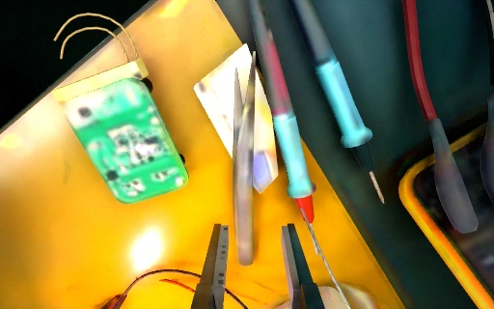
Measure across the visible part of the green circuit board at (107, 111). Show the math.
Real size ≈ 4.2 cm
Edges: (72, 129), (152, 89)
Size in pixels = sqrt((152 - 72)^2 + (129 - 89)^2) = 89 px
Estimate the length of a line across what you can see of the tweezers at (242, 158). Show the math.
Real size ≈ 1.2 cm
Edges: (232, 158), (253, 158)
Size in pixels = 253 - 232 = 21 px
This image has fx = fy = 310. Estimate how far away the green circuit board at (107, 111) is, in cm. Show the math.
Distance from the camera = focal length * real size / size in pixels = 310 * 4.2 / 89 = 14.6 cm
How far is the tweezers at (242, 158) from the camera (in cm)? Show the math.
Distance from the camera = focal length * real size / size in pixels = 310 * 1.2 / 21 = 17.7 cm
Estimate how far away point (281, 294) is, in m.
0.22
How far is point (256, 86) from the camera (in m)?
0.16
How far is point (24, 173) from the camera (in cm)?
18.2
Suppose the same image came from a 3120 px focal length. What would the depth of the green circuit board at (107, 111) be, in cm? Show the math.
Distance from the camera = focal length * real size / size in pixels = 3120 * 4.2 / 89 = 147.2 cm
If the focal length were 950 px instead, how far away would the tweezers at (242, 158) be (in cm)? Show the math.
Distance from the camera = focal length * real size / size in pixels = 950 * 1.2 / 21 = 54.3 cm
